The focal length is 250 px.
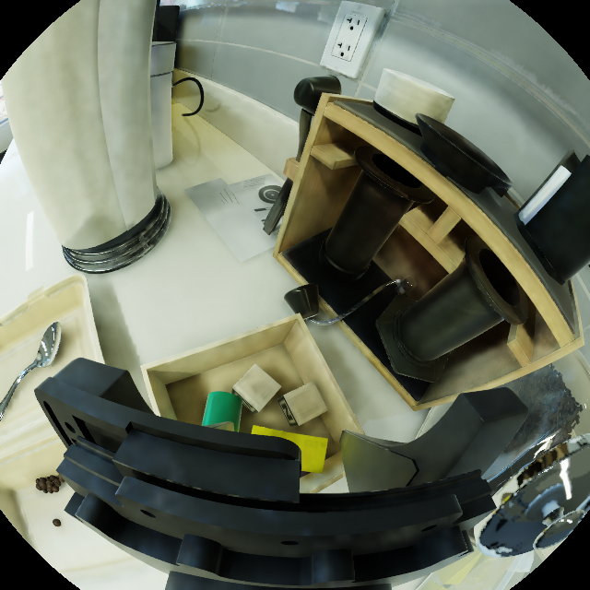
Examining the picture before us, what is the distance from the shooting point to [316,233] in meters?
0.329

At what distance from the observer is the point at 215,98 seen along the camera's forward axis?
41.8cm

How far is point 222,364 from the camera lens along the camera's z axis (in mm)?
220

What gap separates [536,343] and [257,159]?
48.9 cm

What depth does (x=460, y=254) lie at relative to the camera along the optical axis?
0.496 ft

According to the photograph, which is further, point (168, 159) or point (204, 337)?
point (168, 159)

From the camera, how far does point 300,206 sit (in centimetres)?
24.5

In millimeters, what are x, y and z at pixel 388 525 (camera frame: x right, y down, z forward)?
(12, 29, 20)

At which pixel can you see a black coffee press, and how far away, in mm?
[470,294], 158 mm

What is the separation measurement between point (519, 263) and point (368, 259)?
162 millimetres

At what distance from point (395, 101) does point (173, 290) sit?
277mm

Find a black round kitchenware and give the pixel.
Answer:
(475, 172)

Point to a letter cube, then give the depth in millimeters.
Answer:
(253, 388), 189 millimeters

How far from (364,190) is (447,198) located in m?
0.084

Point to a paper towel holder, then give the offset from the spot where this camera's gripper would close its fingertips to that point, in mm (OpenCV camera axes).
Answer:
(140, 230), offset (-175, -161, 107)

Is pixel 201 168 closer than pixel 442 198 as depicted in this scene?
No

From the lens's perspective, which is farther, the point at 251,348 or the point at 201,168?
the point at 201,168

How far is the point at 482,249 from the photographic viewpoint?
16.7cm

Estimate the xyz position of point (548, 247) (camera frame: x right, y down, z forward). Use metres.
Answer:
(0.165, -0.031, 0.101)

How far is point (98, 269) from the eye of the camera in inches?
9.05

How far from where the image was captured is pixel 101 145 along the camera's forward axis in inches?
5.35
